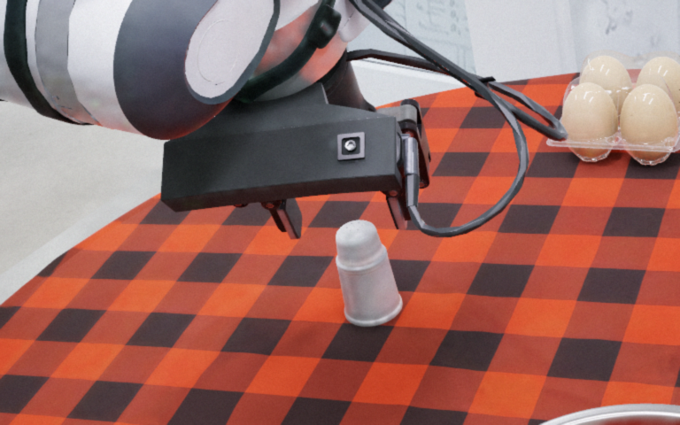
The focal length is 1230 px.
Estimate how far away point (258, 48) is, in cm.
59.1
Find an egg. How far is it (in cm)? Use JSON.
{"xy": [586, 121], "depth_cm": 97.8}
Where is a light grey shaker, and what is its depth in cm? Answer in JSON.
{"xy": [365, 257], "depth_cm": 85.9}
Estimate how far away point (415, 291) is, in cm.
90.8
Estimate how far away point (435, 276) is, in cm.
91.9
